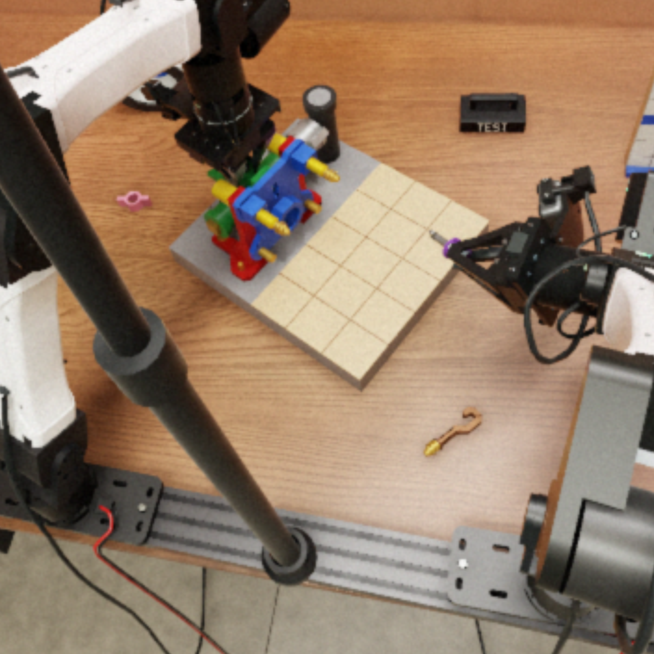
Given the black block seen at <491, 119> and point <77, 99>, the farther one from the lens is the black block seen at <491, 119>.
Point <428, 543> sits 80 cm from the camera.
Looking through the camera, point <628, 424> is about 40 cm away.
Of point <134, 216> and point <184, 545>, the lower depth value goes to point <184, 545>.
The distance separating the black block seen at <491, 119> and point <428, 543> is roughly 54 cm.
